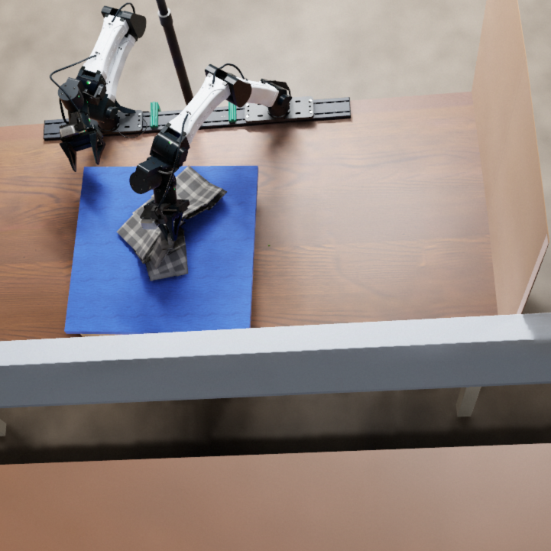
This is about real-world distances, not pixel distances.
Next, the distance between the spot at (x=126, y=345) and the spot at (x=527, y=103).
It comes to 1.05 metres.
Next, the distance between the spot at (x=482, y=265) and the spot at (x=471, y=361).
It comes to 0.54 metres.
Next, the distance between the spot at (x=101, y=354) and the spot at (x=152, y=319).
It comes to 0.32 metres.
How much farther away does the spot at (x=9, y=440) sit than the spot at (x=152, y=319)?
0.79 metres, approximately.
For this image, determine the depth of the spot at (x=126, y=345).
Approximately 2.47 metres.
